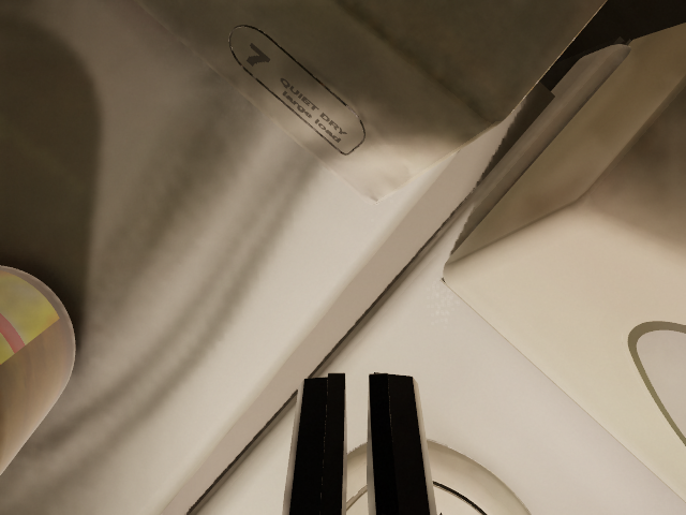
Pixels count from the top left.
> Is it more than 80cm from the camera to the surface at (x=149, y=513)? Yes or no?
No.
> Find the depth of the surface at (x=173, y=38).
31.4cm.
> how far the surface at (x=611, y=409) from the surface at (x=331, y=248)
13.1cm.
